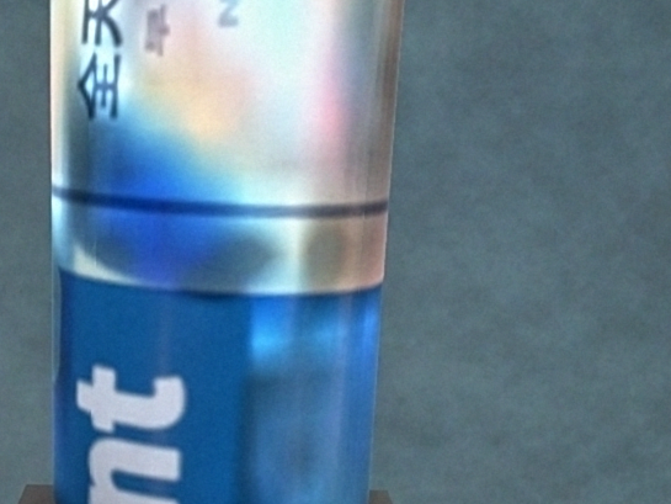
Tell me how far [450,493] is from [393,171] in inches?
2.89

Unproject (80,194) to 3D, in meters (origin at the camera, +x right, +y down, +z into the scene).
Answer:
(-0.028, -0.006, 0.134)

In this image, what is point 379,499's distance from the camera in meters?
0.150

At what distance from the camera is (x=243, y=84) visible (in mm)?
125

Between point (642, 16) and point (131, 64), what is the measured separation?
0.161 m

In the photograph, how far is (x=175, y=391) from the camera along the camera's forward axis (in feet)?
0.423

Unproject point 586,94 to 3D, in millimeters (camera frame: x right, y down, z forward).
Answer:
(52, -33, 265)

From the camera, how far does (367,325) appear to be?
0.443ft

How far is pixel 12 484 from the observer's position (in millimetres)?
266

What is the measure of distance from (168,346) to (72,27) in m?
0.037

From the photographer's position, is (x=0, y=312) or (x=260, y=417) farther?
(x=0, y=312)

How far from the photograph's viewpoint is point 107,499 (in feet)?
0.438

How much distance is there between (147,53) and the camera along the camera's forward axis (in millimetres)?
128

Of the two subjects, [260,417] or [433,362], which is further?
[433,362]

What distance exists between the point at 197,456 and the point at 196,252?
22mm

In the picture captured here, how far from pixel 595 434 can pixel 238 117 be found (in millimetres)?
175

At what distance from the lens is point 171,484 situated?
0.426 ft

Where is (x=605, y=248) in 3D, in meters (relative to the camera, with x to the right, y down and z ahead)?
(0.057, -0.001, 0.271)

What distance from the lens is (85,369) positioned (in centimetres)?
13.5
